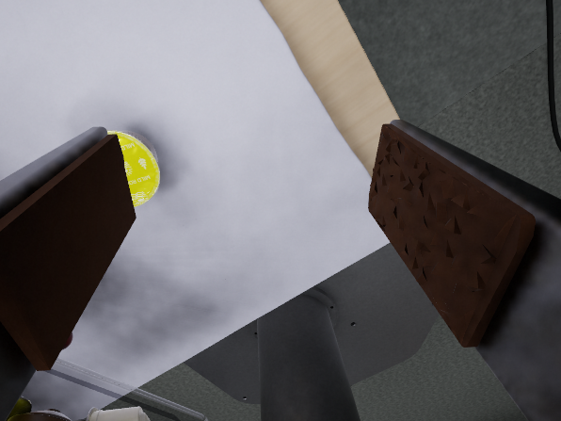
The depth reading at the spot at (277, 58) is 20.6 cm.
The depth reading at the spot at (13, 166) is 22.1 cm.
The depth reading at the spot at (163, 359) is 33.7 cm.
